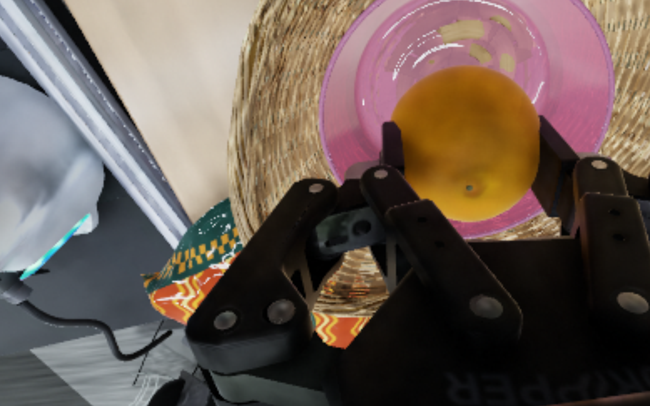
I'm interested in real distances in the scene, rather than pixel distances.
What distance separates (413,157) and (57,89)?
33.9 cm

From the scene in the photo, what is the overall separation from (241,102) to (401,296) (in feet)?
0.371

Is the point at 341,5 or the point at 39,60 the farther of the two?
the point at 39,60

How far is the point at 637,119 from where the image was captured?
171 mm

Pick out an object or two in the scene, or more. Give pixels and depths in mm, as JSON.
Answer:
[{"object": "orange fruit", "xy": [457, 109], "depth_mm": 133}]

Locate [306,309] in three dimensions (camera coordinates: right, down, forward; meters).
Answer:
(-0.003, 0.021, 0.084)

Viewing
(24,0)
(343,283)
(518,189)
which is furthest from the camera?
(24,0)

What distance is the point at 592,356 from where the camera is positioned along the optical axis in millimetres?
67

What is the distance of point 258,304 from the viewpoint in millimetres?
85

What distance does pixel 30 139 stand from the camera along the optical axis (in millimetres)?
360

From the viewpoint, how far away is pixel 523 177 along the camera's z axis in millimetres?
134

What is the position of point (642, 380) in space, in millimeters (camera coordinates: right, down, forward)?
(51, 29, 63)

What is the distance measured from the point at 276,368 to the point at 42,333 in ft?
2.205

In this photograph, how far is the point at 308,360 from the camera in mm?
83

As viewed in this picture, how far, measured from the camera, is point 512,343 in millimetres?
69

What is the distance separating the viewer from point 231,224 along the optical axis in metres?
0.279

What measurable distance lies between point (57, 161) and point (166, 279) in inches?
6.01

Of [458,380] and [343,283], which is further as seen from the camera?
[343,283]
